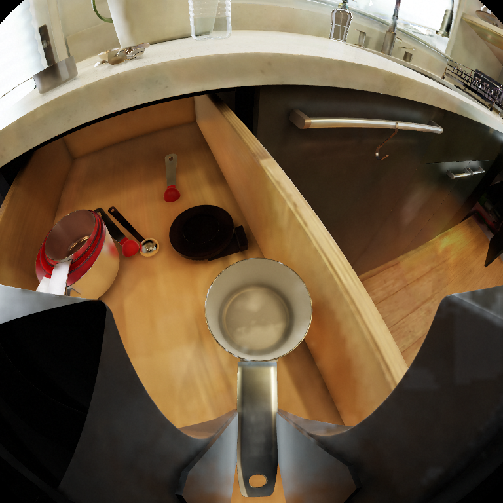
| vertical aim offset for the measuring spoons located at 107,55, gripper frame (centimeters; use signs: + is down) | -32.6 |
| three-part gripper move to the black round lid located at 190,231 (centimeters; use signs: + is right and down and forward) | (-6.0, -7.8, +13.5) |
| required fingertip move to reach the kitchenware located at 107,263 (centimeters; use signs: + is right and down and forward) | (-12.5, -5.7, +8.7) |
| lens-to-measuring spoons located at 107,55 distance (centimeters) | 19.3 |
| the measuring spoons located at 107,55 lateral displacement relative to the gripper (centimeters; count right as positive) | -19.8 |
